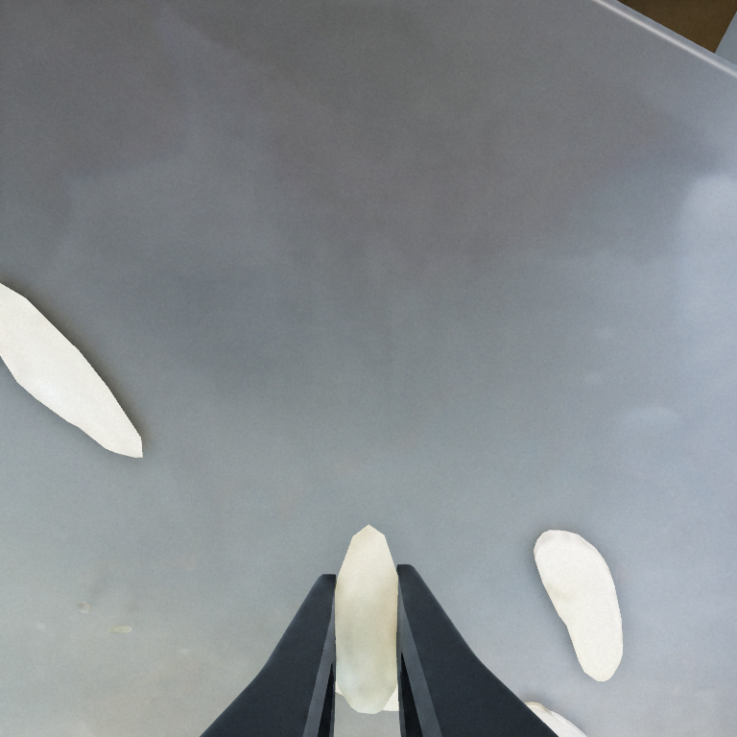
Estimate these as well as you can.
From the viewpoint of this photo, the surface at x=649, y=357 is 15 centimeters away.
The vector from the large mushroom slice at x=594, y=641 to the surface at x=636, y=328 has a length of 11 centimeters.
The surface at x=649, y=357 and the surface at x=553, y=135 sit about 7 centimeters from each other.
The camera's distance to the surface at x=615, y=120 comes out to 13 centimeters.
The distance separating the surface at x=329, y=463 and the surface at x=615, y=120 is roughly 12 centimeters.
In the comparison between the surface at x=553, y=135 and the large mushroom slice at x=594, y=641, the closer to the camera is the surface at x=553, y=135.
